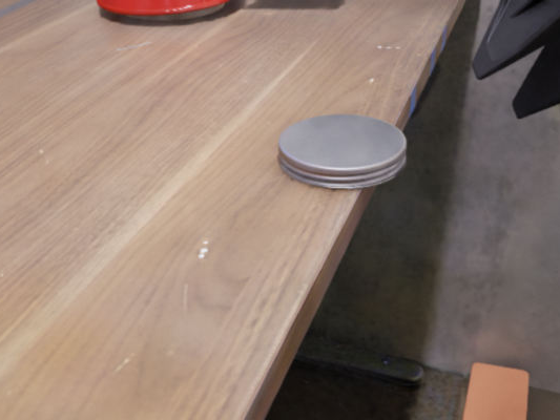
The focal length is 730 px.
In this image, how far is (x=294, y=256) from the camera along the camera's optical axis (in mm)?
394

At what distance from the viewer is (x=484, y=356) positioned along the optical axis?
4.918 ft

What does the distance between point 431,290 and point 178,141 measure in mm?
1036

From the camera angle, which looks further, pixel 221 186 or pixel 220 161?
pixel 220 161

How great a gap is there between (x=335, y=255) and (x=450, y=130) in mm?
921

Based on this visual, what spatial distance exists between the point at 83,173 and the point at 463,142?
3.039 ft

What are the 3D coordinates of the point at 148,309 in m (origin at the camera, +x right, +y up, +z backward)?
(-0.064, -0.049, -0.358)

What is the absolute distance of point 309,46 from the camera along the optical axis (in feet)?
2.262

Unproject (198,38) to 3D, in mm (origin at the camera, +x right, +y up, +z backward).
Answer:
(-81, 169, -719)

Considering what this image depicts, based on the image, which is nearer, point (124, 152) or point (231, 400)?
point (231, 400)

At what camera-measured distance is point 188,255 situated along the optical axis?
39.7 centimetres

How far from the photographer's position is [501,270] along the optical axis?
4.545ft

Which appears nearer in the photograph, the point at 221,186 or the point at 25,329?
the point at 25,329

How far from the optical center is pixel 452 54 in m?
1.214

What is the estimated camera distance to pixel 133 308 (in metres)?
0.359

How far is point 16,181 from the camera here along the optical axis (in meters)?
0.474

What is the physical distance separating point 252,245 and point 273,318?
0.212 ft
